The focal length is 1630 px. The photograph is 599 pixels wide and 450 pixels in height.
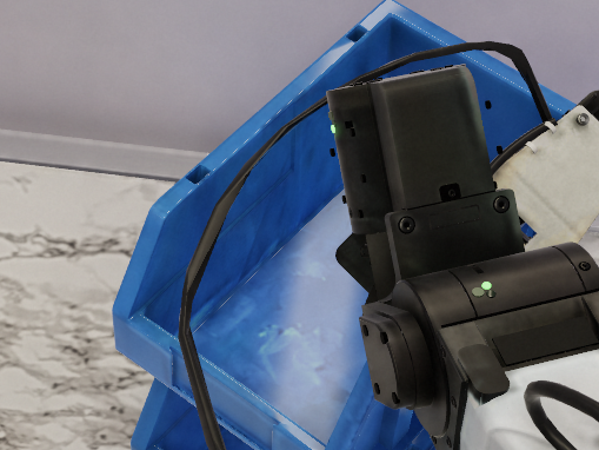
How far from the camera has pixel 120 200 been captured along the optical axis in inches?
44.59

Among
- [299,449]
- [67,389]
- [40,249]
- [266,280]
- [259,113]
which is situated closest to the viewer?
[299,449]

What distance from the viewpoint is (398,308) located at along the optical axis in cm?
59.0

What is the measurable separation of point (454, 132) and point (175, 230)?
0.26 m

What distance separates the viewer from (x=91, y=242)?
3.635ft

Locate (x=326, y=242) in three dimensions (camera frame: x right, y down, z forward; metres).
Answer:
(0.016, 0.010, 0.959)

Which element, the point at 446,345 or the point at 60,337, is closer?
the point at 446,345

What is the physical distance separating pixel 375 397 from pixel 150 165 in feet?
1.97

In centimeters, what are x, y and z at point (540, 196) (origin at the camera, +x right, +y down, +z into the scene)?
(10.7, -1.3, 71.9)

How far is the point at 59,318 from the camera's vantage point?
1.07 m

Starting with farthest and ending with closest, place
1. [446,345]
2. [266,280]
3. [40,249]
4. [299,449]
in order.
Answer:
[40,249], [266,280], [299,449], [446,345]

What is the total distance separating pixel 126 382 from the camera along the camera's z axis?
3.398 ft

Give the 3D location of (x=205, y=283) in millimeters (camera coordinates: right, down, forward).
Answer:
(-52, 32, 901)

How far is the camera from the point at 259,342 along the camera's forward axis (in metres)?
0.91

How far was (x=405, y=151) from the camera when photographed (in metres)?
0.61

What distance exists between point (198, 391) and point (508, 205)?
0.459 ft

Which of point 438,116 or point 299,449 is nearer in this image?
point 438,116

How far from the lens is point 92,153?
3.858 feet

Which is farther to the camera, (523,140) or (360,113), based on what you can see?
(523,140)

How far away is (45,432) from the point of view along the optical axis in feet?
3.31

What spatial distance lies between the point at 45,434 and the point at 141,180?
8.48 inches

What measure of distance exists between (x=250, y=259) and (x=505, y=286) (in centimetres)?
38.1

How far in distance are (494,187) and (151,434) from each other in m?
0.35
